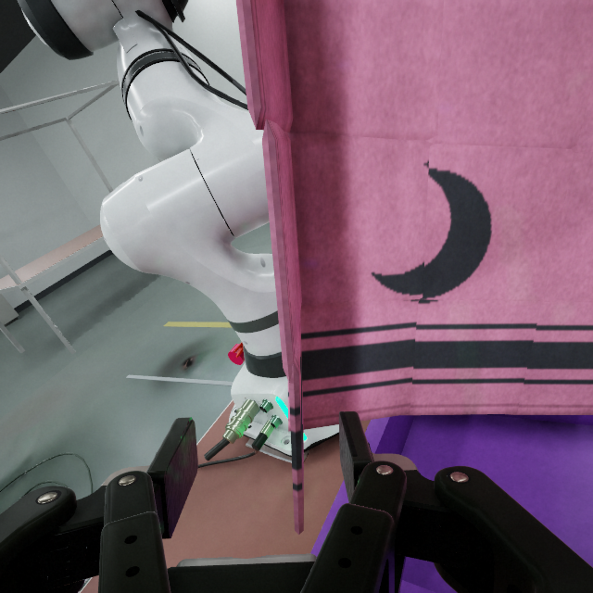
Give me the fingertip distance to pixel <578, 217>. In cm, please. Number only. 19
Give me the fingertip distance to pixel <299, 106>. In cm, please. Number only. 14
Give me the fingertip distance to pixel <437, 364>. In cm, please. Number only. 13
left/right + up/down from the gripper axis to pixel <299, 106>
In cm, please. 1 to the right and 14 up
